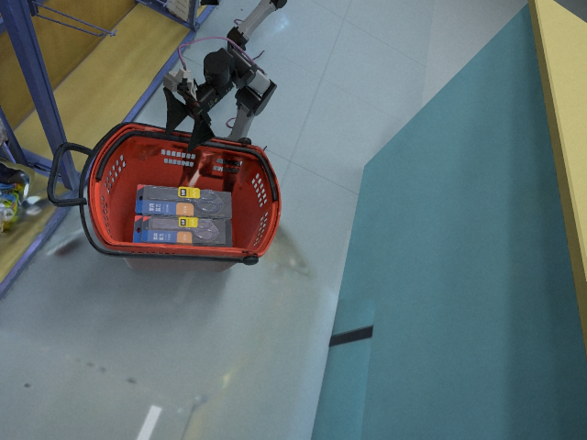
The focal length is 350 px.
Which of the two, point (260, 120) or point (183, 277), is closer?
point (183, 277)

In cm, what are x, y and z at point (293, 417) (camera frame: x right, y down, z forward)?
(-0.2, 65.2, 116.3)

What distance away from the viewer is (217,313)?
3.997 feet

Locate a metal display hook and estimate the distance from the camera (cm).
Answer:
(31, 4), 100.0 cm

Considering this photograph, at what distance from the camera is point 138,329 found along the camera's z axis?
1.109 m

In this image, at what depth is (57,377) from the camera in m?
0.987

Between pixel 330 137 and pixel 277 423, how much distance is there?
4.202 feet

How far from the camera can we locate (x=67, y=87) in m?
1.313

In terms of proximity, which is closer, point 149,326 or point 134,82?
point 149,326

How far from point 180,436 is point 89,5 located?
1524mm

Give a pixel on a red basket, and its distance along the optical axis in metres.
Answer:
[246,204], 1.213 metres

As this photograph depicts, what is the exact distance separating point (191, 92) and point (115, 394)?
2.861 feet

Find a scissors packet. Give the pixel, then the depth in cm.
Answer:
(193,203), 112.3 cm

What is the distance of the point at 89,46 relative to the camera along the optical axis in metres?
1.426

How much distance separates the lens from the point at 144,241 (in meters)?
1.021

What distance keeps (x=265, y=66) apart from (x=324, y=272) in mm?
1122

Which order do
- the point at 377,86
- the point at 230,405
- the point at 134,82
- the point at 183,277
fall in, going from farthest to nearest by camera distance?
the point at 377,86 → the point at 134,82 → the point at 183,277 → the point at 230,405

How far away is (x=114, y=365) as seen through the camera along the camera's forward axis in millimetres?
1047

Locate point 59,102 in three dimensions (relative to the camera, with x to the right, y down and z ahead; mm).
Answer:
(-849, -427, 1277)

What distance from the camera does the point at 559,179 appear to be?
655 millimetres
